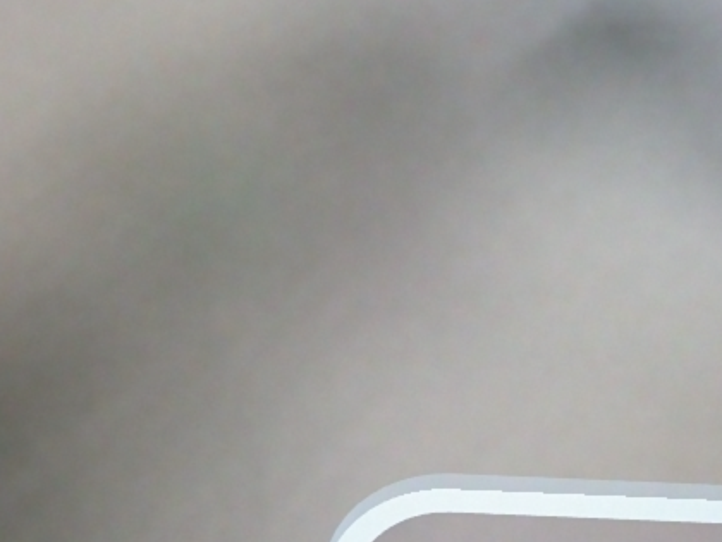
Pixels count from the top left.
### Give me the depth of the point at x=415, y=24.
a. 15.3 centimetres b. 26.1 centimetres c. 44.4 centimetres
c.

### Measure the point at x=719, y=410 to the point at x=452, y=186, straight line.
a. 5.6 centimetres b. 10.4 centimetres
b.

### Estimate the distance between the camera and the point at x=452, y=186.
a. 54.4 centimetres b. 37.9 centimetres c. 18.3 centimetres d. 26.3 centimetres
b.

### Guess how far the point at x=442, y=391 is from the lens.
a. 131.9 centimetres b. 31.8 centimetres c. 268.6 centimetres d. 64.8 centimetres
b.

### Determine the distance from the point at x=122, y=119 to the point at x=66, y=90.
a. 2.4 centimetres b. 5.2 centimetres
a.

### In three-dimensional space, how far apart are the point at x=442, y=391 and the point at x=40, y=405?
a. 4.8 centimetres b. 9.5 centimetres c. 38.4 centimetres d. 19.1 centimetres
b.

